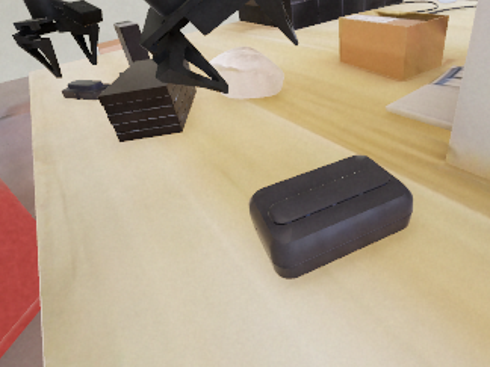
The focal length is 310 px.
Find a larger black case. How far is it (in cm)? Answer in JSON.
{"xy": [353, 198], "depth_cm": 22.1}
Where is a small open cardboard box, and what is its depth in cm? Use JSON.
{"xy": [380, 33], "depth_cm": 49.8}
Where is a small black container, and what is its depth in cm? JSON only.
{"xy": [76, 89], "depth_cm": 61.3}
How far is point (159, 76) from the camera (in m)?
0.275
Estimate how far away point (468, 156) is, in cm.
28.0
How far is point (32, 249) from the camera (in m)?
1.006
